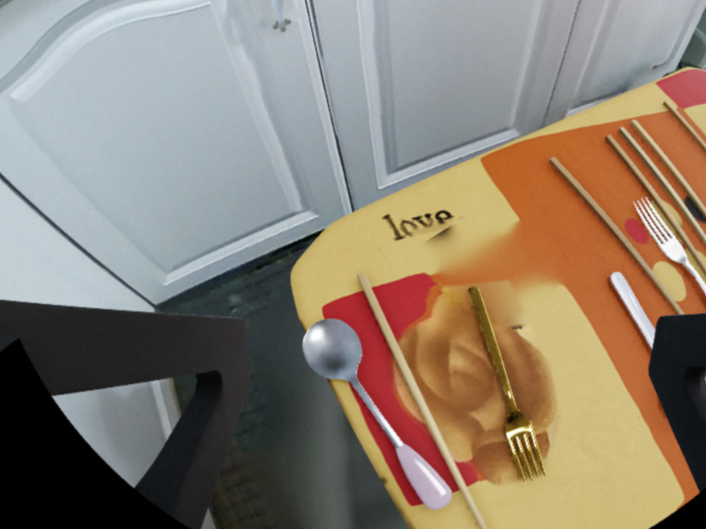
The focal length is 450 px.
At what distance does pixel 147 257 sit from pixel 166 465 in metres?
0.747

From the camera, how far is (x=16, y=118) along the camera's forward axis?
1.378ft

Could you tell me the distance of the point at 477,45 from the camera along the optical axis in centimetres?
61.6

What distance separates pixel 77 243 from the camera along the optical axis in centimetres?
63.2

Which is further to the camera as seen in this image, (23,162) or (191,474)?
(23,162)

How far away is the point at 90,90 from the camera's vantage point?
17.56 inches

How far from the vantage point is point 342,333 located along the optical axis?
0.331m

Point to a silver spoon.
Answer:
(334, 351)

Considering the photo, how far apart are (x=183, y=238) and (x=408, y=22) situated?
0.497 meters

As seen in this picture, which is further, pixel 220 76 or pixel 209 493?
pixel 220 76

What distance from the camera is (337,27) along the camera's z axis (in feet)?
1.697

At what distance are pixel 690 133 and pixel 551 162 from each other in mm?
185

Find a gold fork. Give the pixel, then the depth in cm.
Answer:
[519, 428], 28.2 cm

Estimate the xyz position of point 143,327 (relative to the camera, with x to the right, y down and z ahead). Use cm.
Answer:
(-3.0, 0.9, 5.9)

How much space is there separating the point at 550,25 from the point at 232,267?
725mm

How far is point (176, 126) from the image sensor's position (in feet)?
1.803

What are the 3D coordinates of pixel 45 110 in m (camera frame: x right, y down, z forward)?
(-0.374, -0.180, 0.435)

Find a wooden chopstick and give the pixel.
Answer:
(653, 171)

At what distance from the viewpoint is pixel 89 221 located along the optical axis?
1.999 feet

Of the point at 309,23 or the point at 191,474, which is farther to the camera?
the point at 309,23
